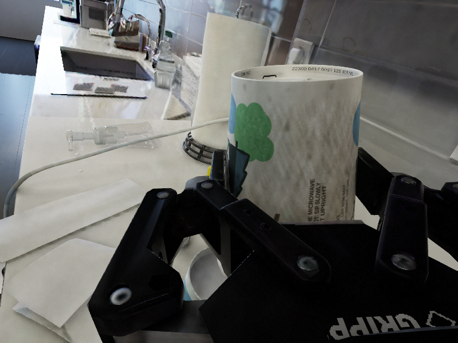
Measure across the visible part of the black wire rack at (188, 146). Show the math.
Actual size: about 4.4 cm
Edges: (192, 157), (203, 144)
Size in the image = sqrt((203 - 192)^2 + (157 - 144)^2) = 17 px
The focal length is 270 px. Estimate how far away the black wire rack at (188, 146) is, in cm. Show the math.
Distance from the camera = focal length * actual size / size in the image = 270 * 4.4 / 17 = 69.9 cm
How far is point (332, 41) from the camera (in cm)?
61.1
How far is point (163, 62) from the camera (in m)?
1.139
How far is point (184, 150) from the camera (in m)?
0.703
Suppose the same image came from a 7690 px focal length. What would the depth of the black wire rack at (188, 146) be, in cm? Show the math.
Distance from the camera = focal length * actual size / size in the image = 7690 * 4.4 / 17 = 1990.4 cm
